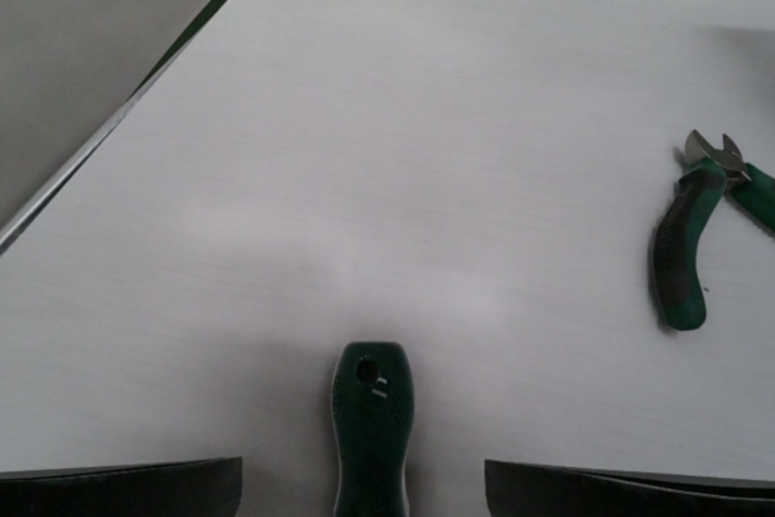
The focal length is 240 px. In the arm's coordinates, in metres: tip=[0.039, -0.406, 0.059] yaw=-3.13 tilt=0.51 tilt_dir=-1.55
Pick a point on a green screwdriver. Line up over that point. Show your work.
Green screwdriver: at (379, 444)
Where the gripper would land: (360, 436)
Gap right in the picture ≈ 0.007 m
Gap up in the picture ≈ -0.002 m
Picture right, in the arm's axes = (cos(yaw), sin(yaw)) = (cos(-3.13), sin(-3.13)) = (-1.000, -0.012)
Picture up, in the arm's axes = (-sin(yaw), cos(yaw)) = (0.012, -1.000)
Move = gap right * picture right + gap up * picture up = 0.007 * (-1.000, -0.012) + (-0.002) * (0.012, -1.000) = (-0.007, 0.002) m
Goal = tip + move = (0.039, -0.406) + (-0.007, 0.002) = (0.032, -0.404) m
Length of the move = sqrt((-0.007)^2 + 0.002^2) = 0.007 m
Lined up before the move (within 0.02 m)? 0.007 < 0.02, so yes
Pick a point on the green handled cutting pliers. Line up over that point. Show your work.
Green handled cutting pliers: at (683, 297)
Where the gripper would land: (360, 436)
Gap right in the picture ≈ 0.164 m
Gap up in the picture ≈ 0.053 m
Picture right, in the arm's axes = (cos(yaw), sin(yaw)) = (cos(-3.13), sin(-3.13)) = (-1.000, -0.012)
Picture up, in the arm's axes = (-sin(yaw), cos(yaw)) = (0.012, -1.000)
Move = gap right * picture right + gap up * picture up = 0.164 * (-1.000, -0.012) + 0.053 * (0.012, -1.000) = (-0.163, -0.055) m
Goal = tip + move = (0.039, -0.406) + (-0.163, -0.055) = (-0.124, -0.461) m
Length of the move = sqrt((-0.163)^2 + (-0.055)^2) = 0.172 m
Lined up before the move (within 0.02 m)? 0.172 >= 0.02, so no
